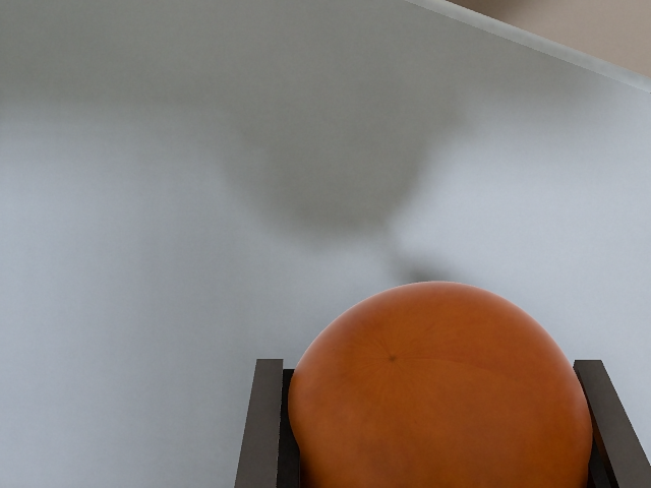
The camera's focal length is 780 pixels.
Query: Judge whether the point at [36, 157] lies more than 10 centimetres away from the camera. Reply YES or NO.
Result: YES
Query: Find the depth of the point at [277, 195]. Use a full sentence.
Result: The point at [277, 195] has a depth from the camera of 17.4 centimetres.
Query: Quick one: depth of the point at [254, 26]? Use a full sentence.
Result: Relative to the camera, the point at [254, 26] sits at a depth of 17.1 centimetres.
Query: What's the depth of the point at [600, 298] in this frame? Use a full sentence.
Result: The distance from the camera to the point at [600, 298] comes out to 17.7 centimetres.
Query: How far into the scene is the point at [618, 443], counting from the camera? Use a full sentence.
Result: The distance from the camera to the point at [618, 443] is 10.8 centimetres.
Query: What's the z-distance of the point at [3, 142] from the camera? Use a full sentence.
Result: In camera coordinates, the point at [3, 142] has a depth of 17.3 centimetres.
